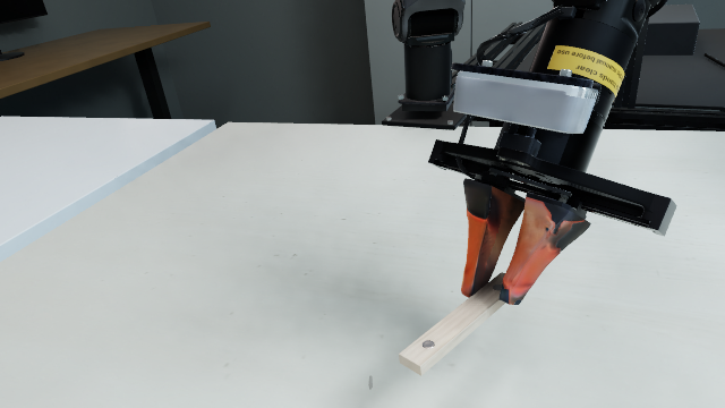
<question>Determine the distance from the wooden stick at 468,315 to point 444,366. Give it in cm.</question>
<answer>I get 5.2 cm.</answer>
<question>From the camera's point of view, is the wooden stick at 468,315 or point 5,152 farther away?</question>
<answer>I'd go with point 5,152.</answer>
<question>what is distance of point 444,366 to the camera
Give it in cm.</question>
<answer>Close to 35.1 cm.</answer>
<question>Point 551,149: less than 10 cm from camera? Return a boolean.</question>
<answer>false</answer>
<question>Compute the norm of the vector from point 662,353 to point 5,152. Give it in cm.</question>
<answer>approx 99.5 cm</answer>
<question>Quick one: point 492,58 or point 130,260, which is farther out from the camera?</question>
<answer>I think point 492,58.</answer>
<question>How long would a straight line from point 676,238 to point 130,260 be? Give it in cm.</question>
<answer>Around 53.4 cm, point to point.</answer>
